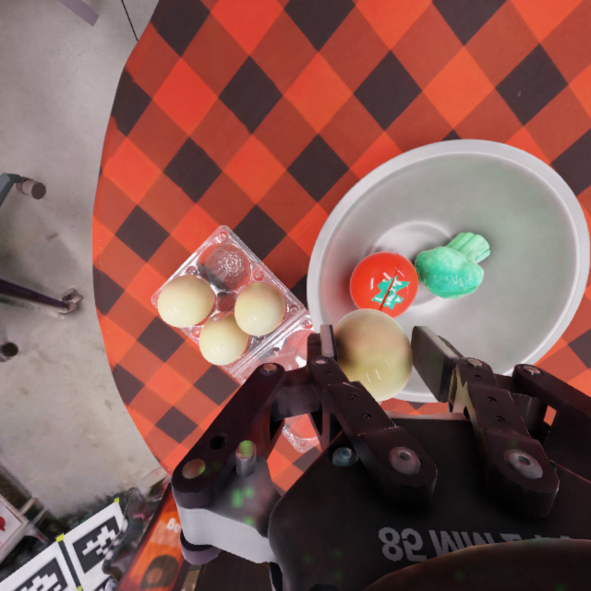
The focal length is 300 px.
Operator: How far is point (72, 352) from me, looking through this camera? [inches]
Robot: 48.5 inches
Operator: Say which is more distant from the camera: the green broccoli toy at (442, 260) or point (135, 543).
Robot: Point (135, 543)
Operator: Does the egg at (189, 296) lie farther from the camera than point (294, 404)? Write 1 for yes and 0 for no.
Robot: 1
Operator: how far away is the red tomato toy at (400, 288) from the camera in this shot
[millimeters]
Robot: 252 millimeters
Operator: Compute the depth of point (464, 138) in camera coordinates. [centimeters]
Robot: 25.4 centimeters
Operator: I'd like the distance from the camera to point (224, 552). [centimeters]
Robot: 129.5 centimeters
